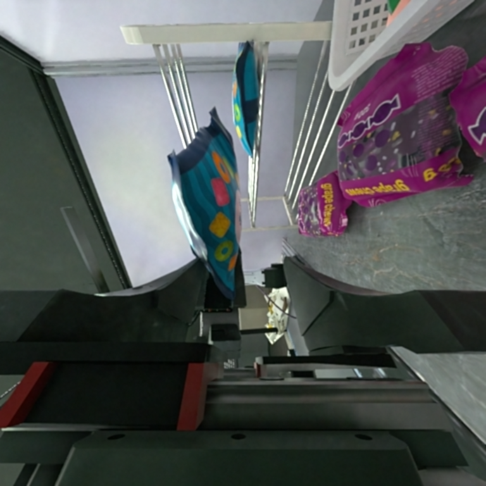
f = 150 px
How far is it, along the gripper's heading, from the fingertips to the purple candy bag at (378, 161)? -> Approx. 112 mm.
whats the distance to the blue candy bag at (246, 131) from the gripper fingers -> Approx. 286 mm.
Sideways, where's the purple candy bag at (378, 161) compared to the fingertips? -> Right: 168 mm.
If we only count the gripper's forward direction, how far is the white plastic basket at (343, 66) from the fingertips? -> Approx. 243 mm.
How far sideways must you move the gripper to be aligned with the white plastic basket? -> Right: 142 mm.
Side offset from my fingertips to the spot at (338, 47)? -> Right: 133 mm.
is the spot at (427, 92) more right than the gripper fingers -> Yep.
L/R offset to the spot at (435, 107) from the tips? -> Right: 178 mm.
